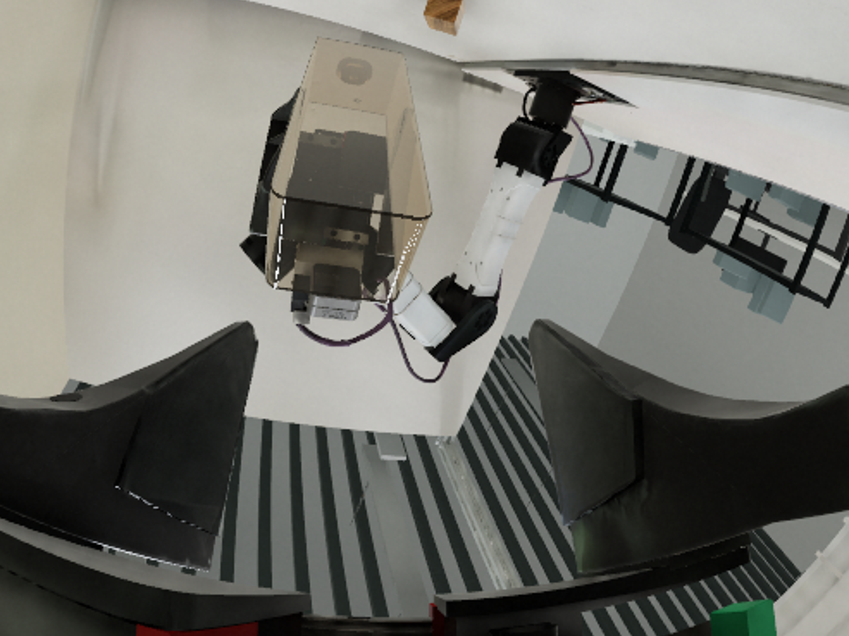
**How far forward must the end effector still travel before its fingertips come level with the wood block? [cm] Leave out the unit.**
32.5

**Operator check: the translucent plastic box at pixel (x=329, y=219) left or right of TCP?**
left

**How far does the hand have to reach forward to get level with the translucent plastic box at pixel (x=329, y=219)? [cm] Leave out the unit.**
6.8

**Which way is the wood block from the gripper, left or right?**
right

